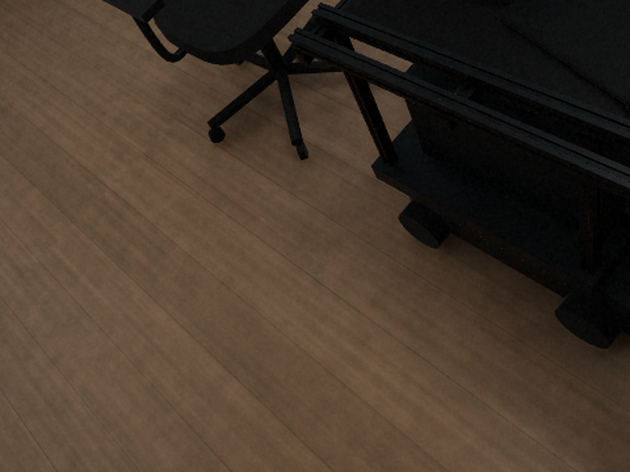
What's the camera's distance to the spot at (408, 4)? Use a full sentence.
Answer: In camera coordinates, the spot at (408, 4) has a depth of 4 feet.
From the camera, how far is the spot at (555, 464)? Use a full sentence.
Answer: The camera sees the spot at (555, 464) at a depth of 5 feet.
In this picture, how far from the camera is the spot at (402, 215)? Use a full sentence.
Answer: Relative to the camera, the spot at (402, 215) sits at a depth of 6 feet.
Between the spot at (256, 362) and the spot at (524, 426), which is further from where the shot was taken? Use a full sentence.
Answer: Depth comparison of the spot at (524, 426) and the spot at (256, 362): the farther is the spot at (256, 362).
How far away does the spot at (239, 367) sit from the point where this was shot? Use a full sentence.
Answer: The spot at (239, 367) sits 6 feet from the camera.
Estimate the distance from the camera to the spot at (604, 215). Use a full sentence.
Answer: Seen from the camera, the spot at (604, 215) lies at a depth of 4 feet.
If I drew a straight line from the spot at (555, 464) to the spot at (402, 215), how long would it be? Use a full sentence.
Answer: The direct distance between the spot at (555, 464) and the spot at (402, 215) works out to 2 feet.
Tell me how far it is between the spot at (239, 367) and the spot at (604, 215). Use a full sentence.
Answer: The spot at (239, 367) and the spot at (604, 215) are 3 feet apart.
